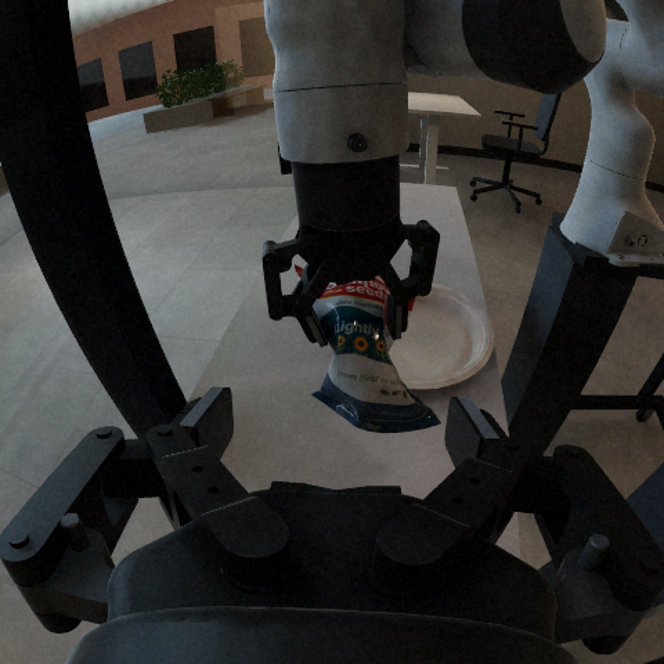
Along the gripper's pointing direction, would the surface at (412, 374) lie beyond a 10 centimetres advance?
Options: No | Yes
Yes
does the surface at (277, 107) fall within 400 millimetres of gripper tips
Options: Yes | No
Yes
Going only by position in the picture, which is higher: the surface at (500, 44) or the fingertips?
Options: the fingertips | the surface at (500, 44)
the surface at (500, 44)
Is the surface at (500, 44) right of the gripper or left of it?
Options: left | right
right
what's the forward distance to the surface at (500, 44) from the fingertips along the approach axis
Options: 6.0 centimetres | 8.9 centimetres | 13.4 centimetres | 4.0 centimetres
4.0 centimetres
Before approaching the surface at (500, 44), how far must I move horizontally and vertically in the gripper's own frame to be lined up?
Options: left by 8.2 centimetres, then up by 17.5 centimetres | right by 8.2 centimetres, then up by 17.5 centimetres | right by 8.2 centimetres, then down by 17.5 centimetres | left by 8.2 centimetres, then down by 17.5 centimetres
right by 8.2 centimetres, then up by 17.5 centimetres
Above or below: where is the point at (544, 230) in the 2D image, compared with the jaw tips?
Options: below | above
above
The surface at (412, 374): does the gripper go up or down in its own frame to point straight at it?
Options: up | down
down
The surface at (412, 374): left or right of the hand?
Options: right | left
right
